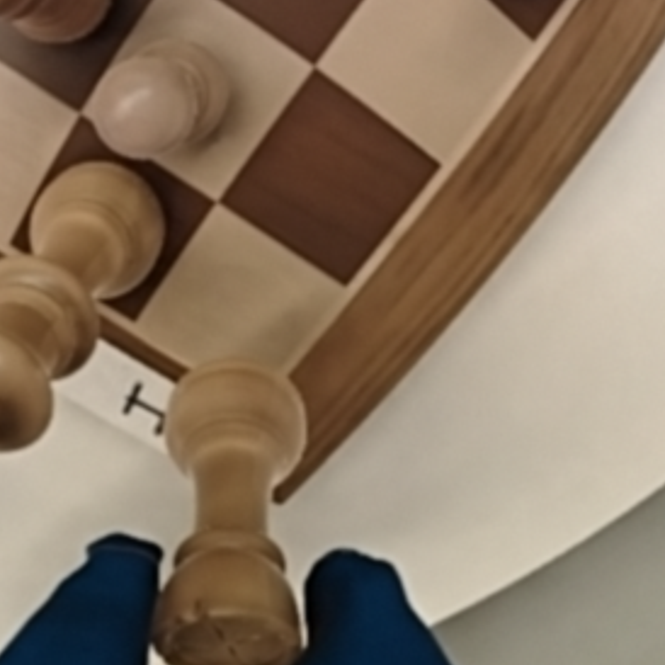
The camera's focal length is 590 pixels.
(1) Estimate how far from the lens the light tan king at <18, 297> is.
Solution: 79 mm
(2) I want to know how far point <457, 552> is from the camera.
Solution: 225 mm
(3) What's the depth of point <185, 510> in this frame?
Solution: 197 mm
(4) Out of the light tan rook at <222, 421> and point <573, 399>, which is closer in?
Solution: the light tan rook at <222, 421>
